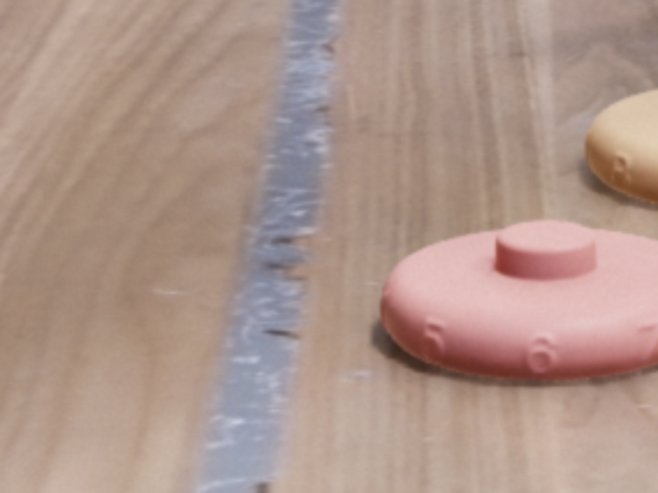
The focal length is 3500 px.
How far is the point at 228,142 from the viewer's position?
110.2 cm

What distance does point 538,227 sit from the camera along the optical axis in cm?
91.2

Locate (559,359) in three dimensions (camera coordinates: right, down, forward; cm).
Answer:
(5.7, 2.8, 87.2)

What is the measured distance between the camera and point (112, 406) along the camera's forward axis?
2.860 feet

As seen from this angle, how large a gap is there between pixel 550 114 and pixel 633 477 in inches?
12.67

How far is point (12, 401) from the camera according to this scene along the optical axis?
2.878ft

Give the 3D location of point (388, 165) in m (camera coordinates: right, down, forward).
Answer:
(0.018, -0.025, 1.071)

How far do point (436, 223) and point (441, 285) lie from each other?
0.375ft

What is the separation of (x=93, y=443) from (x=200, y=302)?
0.109m

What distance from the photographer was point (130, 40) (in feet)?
4.048

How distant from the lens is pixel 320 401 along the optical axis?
0.870m

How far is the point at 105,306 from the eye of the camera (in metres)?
0.947

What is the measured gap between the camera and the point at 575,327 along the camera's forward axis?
0.872 m

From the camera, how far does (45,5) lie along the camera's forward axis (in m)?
1.289

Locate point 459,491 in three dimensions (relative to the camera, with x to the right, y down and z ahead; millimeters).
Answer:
(30, 56, 809)
